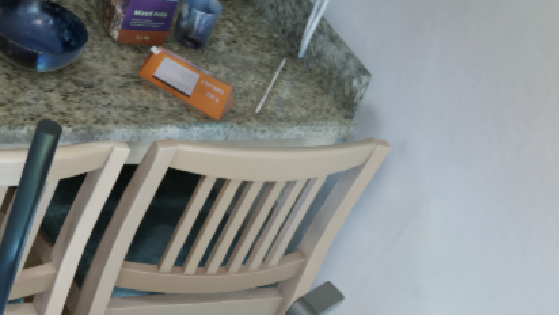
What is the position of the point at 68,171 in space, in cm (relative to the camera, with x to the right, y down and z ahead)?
(-33.5, 2.2, 242.5)

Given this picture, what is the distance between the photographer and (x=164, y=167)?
254.0 cm

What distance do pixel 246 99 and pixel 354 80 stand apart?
206 mm

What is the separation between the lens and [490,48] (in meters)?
2.599

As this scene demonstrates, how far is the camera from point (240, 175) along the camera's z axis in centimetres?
259.8

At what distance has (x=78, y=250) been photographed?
261.1cm

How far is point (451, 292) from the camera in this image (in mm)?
2692

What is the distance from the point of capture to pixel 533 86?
2516 millimetres

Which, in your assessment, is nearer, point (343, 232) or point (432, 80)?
point (432, 80)

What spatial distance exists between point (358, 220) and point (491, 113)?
0.415 meters

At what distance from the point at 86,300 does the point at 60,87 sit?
389 mm

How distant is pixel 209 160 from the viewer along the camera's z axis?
8.369ft

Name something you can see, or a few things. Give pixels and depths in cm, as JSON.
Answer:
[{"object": "jar", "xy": [147, 4], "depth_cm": 280.4}, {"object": "orange packet", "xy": [179, 75], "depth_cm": 277.3}, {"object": "wooden chair", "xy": [135, 250], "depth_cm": 291.6}, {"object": "dark blue bowl", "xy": [15, 21], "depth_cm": 274.6}]

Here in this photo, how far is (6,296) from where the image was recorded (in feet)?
5.902

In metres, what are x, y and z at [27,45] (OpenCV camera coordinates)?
(-0.450, -0.201, 2.727)

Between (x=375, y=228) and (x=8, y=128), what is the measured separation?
73.7cm
